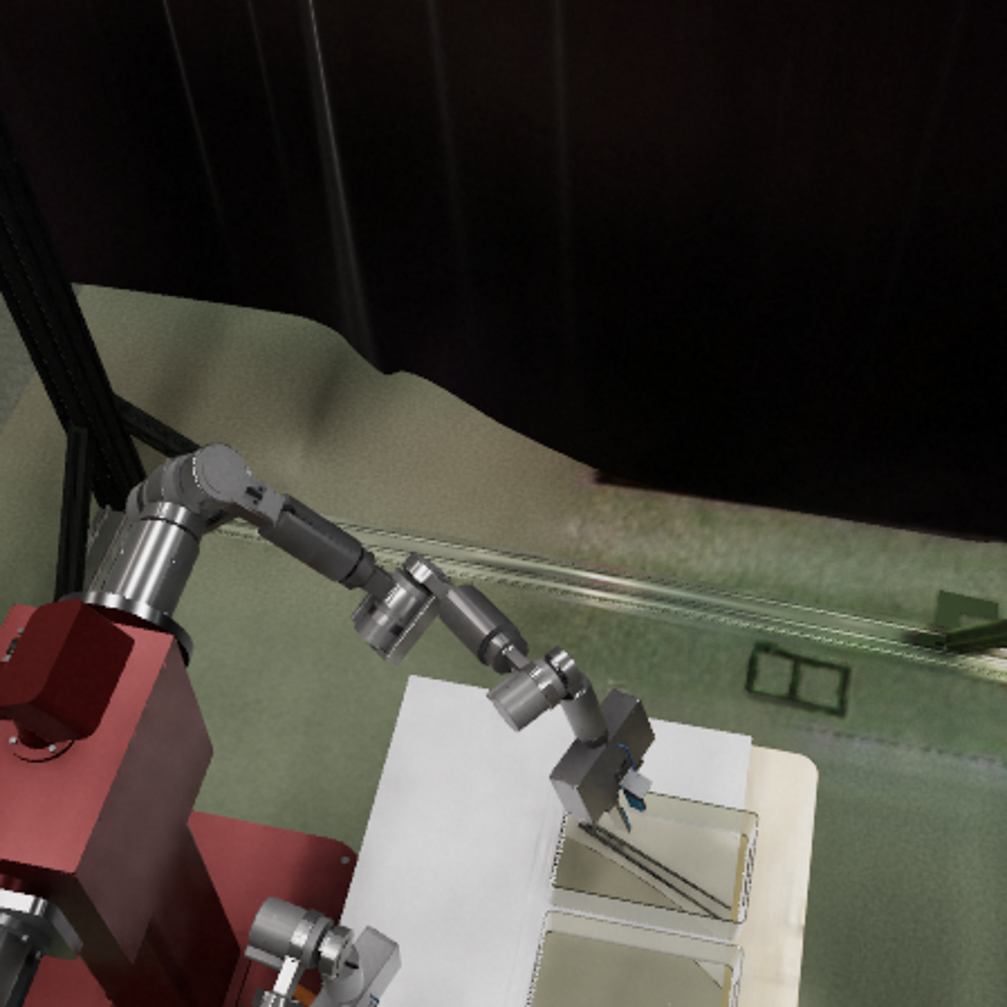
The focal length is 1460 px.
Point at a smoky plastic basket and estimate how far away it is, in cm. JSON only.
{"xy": [669, 821], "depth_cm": 201.2}
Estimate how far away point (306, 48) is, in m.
2.669
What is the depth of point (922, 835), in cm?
272.0
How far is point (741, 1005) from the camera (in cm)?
190.0
